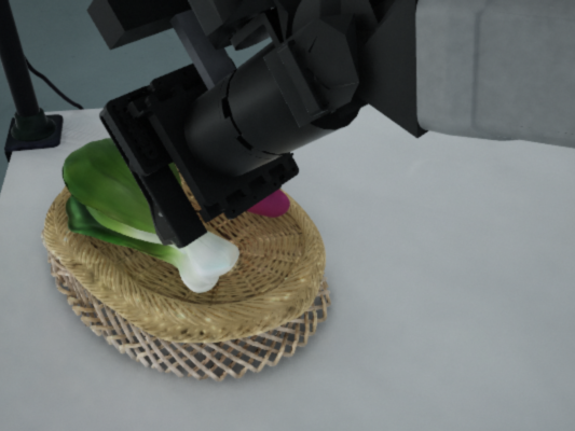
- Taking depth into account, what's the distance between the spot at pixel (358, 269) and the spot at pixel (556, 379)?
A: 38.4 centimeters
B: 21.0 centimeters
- B
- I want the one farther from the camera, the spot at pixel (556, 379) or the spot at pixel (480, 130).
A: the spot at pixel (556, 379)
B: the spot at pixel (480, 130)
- A
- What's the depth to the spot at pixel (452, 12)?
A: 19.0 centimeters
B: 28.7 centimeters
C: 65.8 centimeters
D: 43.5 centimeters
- A
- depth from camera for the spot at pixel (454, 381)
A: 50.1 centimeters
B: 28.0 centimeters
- A
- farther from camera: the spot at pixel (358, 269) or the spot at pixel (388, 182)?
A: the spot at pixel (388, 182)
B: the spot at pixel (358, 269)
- A
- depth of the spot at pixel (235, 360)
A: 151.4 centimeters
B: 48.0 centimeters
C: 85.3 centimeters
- B
